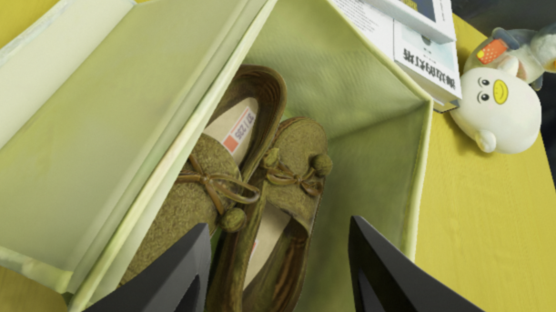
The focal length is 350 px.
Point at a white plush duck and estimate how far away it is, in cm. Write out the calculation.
Position in the image: (512, 119)
Opposite edges: (474, 68), (519, 152)
Span in pixels = sqrt((519 - 474)^2 + (152 - 68)^2) = 95 px
True span: about 18.3 cm
Depth = focal length * true span / span in pixels = 350 * 18.3 / 95 = 67.4 cm
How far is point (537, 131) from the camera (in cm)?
66.5
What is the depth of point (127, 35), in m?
0.32
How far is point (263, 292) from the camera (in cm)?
32.4
